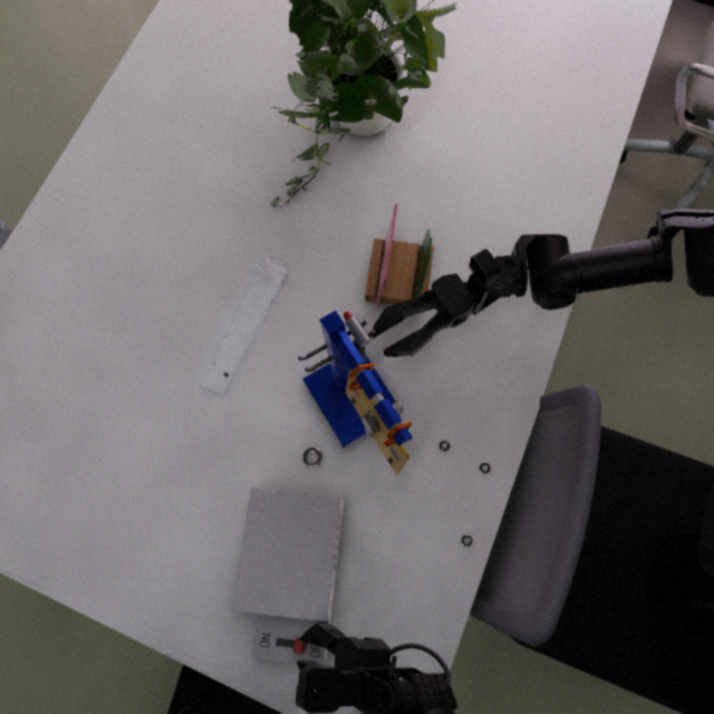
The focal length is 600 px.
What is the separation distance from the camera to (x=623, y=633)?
1.389m

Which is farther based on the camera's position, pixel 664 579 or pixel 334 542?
pixel 664 579

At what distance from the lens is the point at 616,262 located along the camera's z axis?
1.028m

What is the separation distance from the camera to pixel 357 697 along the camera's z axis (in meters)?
0.738

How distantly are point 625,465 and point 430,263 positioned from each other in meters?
0.767

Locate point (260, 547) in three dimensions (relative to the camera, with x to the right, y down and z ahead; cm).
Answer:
(-16.0, 31.6, 99.5)

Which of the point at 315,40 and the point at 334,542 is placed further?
the point at 315,40

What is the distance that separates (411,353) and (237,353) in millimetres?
363

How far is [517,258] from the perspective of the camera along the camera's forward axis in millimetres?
1065

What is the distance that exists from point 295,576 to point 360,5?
102.7 cm

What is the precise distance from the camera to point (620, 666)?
4.482 ft

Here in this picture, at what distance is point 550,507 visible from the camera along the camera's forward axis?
3.295 feet

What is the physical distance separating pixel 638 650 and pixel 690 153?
5.149ft

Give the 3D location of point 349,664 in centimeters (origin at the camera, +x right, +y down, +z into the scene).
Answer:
(-1.0, 40.5, 78.8)

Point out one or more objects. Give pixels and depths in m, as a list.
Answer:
- translucent flat strip (227, 359): 1.189 m
- light grey box (295, 557): 0.988 m
- blue stand (328, 388): 1.145 m
- pink plate (394, 216): 1.128 m
- green plate (426, 251): 1.120 m
- potted green plant (357, 63): 1.097 m

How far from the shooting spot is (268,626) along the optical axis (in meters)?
0.988

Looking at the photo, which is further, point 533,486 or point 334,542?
point 533,486

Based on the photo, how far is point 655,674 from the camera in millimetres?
1359
